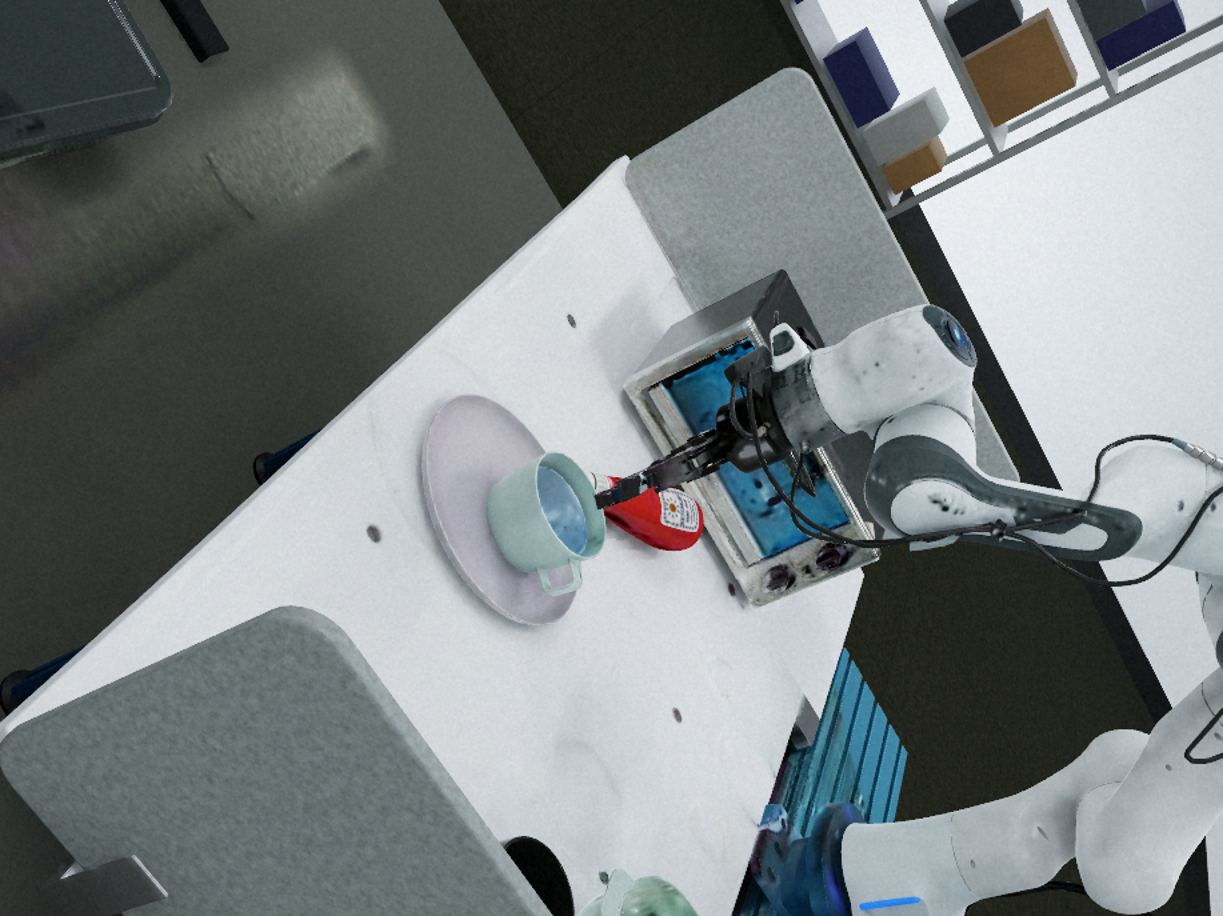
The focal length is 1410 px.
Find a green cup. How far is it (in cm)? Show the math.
Position in the image: (512, 514)
Endpoints: (517, 469), (582, 578)
Size in the image = √((582 - 517)² + (578 - 469)²) = 127 px
True size ≈ 13.8 cm
Distance from the camera = focal length · true size / size in the image = 1410 · 13.8 / 127 = 153.2 cm
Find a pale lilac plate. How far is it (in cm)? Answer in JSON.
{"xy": [471, 447], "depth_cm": 156.4}
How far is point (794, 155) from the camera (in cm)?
204.7
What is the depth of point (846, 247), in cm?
209.8
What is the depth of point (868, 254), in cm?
209.3
